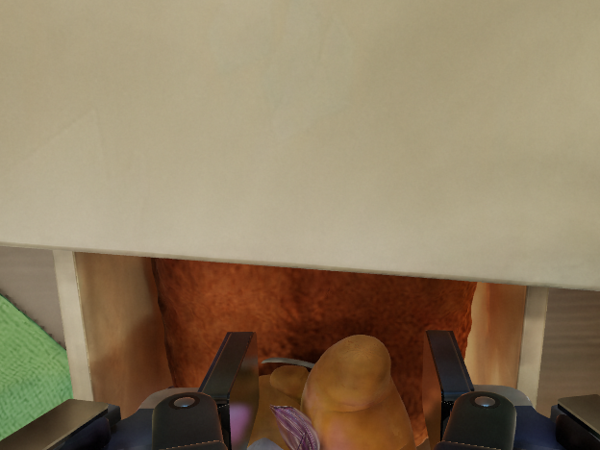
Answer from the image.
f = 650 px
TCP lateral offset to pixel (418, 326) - 2 cm right
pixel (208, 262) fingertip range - 5 cm
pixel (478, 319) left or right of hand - right
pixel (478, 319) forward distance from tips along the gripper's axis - 4 cm
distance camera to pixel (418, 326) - 19 cm
